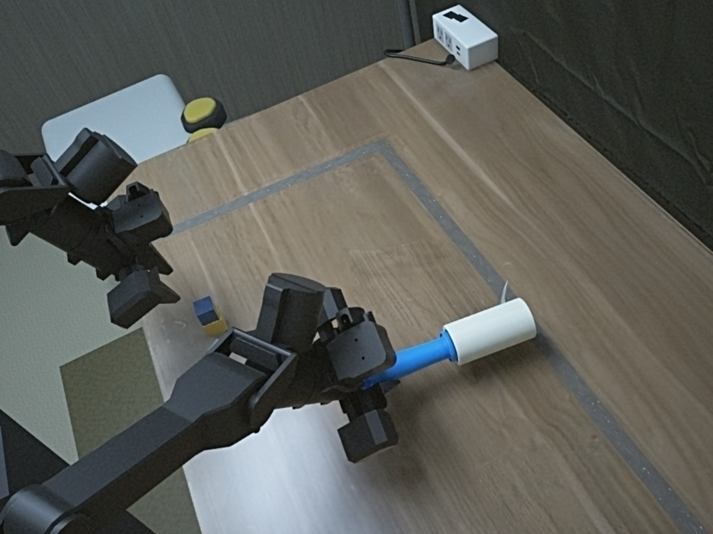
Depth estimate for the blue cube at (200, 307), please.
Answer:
0.894 metres
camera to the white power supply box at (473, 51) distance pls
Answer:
1.177 metres
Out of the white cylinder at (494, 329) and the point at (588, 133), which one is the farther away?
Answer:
The point at (588, 133)
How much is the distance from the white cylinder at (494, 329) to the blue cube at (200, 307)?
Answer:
0.386 metres
